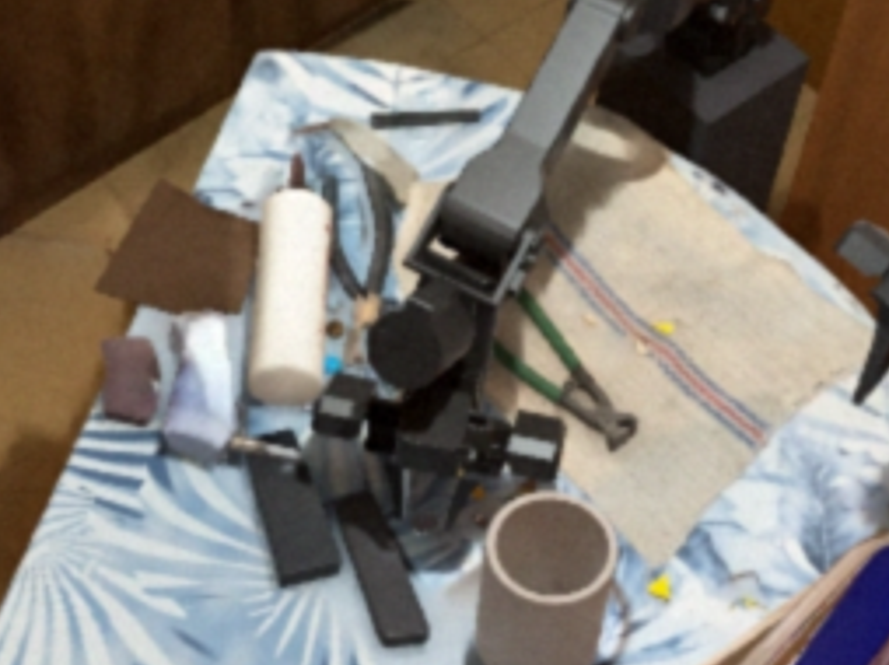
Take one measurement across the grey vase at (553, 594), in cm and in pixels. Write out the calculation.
Actual size ≈ 8.7 cm
Opposite edges: (480, 580), (605, 605)
Apparent size = √((605 − 480)² + (605 − 580)²) = 127 px
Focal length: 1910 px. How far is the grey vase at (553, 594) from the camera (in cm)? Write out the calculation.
Depth = focal length × actual size ÷ apparent size = 1910 × 8.7 ÷ 127 = 130.8 cm
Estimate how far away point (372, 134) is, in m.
1.703
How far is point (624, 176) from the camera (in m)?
1.711
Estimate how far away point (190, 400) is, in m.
1.486
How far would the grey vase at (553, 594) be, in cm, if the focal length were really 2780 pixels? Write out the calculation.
Depth = focal length × actual size ÷ apparent size = 2780 × 8.7 ÷ 127 = 190.4 cm
